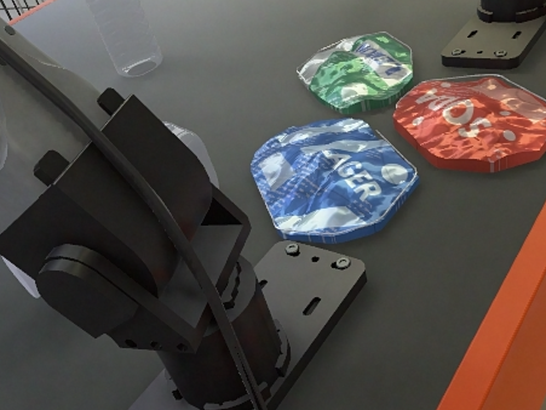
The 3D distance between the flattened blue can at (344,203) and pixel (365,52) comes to 23.6 cm.
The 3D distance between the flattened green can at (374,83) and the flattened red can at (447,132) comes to 12.1 cm.
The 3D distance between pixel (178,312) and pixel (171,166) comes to 6.4 cm.
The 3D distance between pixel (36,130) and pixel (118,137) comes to 3.3 cm.
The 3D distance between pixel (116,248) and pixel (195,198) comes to 5.1 cm.
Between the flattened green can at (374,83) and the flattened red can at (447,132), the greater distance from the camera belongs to the flattened green can.
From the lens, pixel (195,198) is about 26.4 cm away.
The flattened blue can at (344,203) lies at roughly 40.7 cm from the camera.
